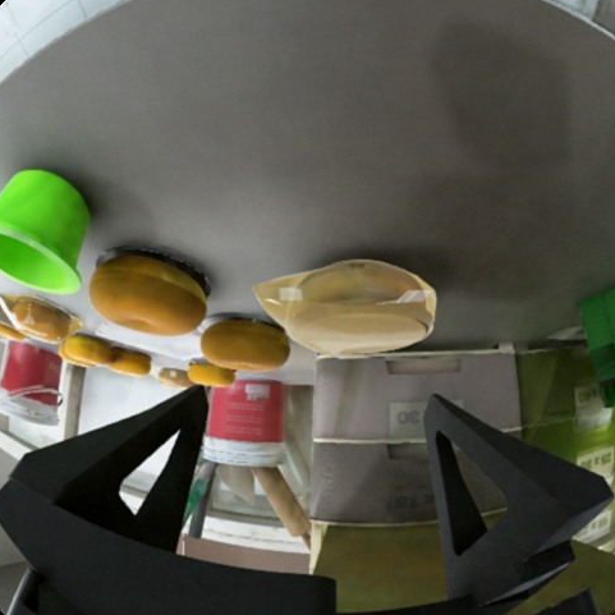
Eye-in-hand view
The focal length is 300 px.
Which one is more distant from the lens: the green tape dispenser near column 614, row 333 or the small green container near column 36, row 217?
the green tape dispenser
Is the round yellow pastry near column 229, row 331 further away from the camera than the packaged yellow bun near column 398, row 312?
yes
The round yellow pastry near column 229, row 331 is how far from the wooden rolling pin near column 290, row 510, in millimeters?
~449 millimeters
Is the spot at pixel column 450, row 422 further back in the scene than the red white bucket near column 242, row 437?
no
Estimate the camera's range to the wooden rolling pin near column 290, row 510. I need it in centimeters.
~49.2 centimeters
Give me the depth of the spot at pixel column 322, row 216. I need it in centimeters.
~13.4 centimeters
